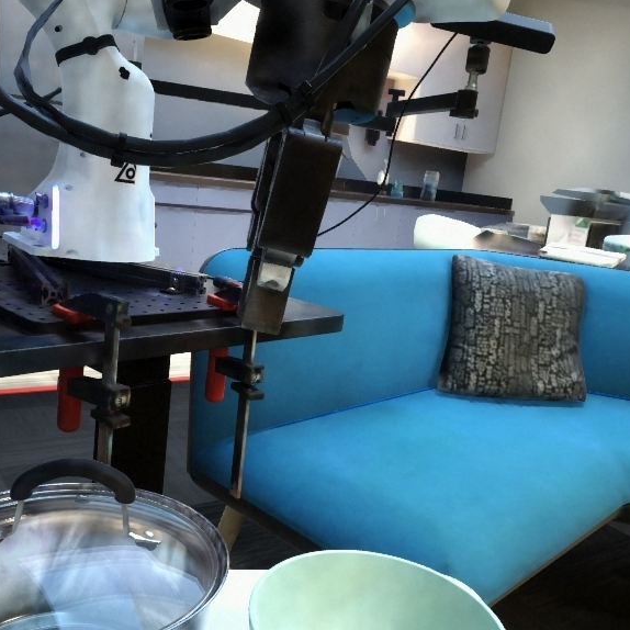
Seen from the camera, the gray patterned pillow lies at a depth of 1.7 m.
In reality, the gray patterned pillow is 0.3 m wide.
